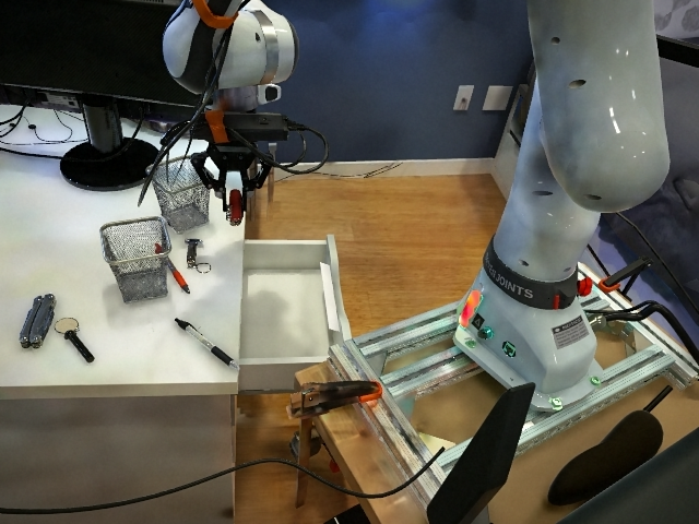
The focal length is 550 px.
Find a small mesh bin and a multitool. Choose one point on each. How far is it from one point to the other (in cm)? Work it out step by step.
Small mesh bin: pixel (144, 293), depth: about 89.8 cm
Multitool: pixel (39, 324), depth: about 83.3 cm
Difference across the image: about 14.1 cm
Depth difference = 89.8 - 83.3 = 6.5 cm
Total distance = sqrt(difference across the image^2 + depth difference^2) = sqrt(14.1^2 + 6.5^2) = 15.5 cm
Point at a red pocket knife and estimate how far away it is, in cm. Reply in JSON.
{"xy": [237, 216], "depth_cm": 93.2}
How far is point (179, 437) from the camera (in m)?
1.017
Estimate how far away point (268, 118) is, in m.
0.816
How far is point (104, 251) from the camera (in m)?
0.832
